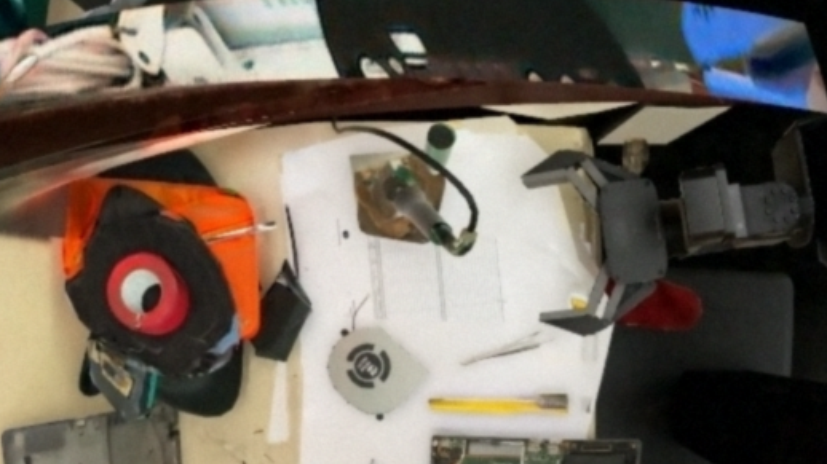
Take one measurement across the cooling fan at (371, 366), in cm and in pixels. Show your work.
Actual span ≈ 9.6 cm
Endpoints: (343, 329), (400, 404)
Apparent span = √((400 - 343)² + (404 - 329)²) = 94 px
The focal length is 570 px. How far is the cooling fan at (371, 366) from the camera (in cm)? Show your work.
Distance = focal length · actual span / apparent span = 570 · 9.6 / 94 = 58.2 cm
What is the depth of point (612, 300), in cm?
42.4
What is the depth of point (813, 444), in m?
0.529
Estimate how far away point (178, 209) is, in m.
0.496
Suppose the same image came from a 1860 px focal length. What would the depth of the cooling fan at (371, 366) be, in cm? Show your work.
Distance = focal length · actual span / apparent span = 1860 · 9.6 / 94 = 190.0 cm
